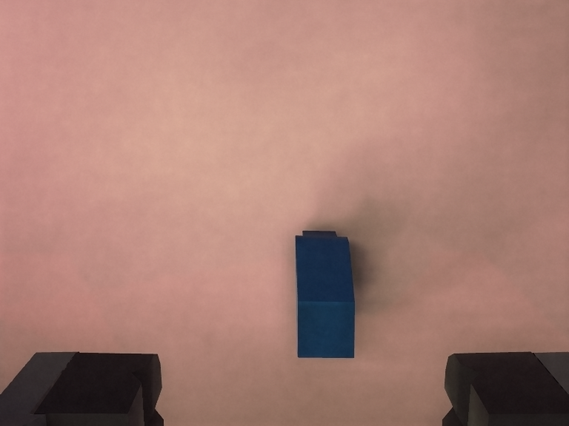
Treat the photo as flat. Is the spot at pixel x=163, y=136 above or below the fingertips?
Above.

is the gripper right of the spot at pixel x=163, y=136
Yes.

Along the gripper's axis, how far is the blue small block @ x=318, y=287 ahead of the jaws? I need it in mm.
About 21 mm.

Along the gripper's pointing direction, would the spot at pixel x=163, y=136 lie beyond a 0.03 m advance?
Yes.

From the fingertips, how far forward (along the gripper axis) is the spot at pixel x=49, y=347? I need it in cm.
About 4.4 cm.

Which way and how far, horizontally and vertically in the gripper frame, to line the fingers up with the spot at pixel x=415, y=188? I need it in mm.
22 mm to the right, 19 mm up.

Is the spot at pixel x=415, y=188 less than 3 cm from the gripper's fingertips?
No.

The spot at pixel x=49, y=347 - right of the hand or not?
No.

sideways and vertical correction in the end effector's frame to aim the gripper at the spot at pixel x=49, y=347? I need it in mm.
49 mm to the left, 13 mm down.

